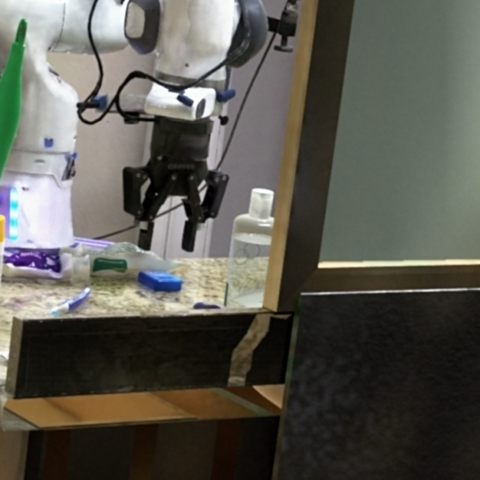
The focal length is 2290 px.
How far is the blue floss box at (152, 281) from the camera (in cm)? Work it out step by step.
Physical size ≈ 5.9 cm
Opposite edges: (137, 281), (182, 281)
Apparent size = 182 - 137 = 45 px
Distance from the camera = focal length × physical size / apparent size = 2290 × 5.9 / 45 = 300.2 cm
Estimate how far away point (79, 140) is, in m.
4.405
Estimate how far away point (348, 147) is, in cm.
246.7
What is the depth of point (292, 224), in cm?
243.7
